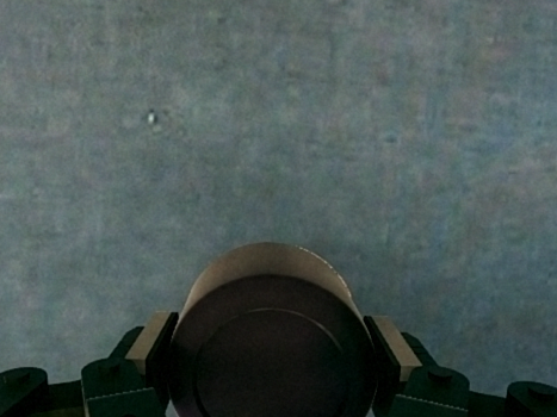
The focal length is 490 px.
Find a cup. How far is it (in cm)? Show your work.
Location: (277, 319)
Opposite edges: (173, 333), (378, 361)
Apparent span = sqrt((378 - 173)^2 + (361 - 333)^2) = 207 px
Real span: about 5.4 cm
Distance = focal length * real span / apparent span = 490 * 5.4 / 207 = 12.8 cm
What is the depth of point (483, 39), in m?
0.21
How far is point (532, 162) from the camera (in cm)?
21.1
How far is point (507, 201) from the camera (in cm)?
21.2
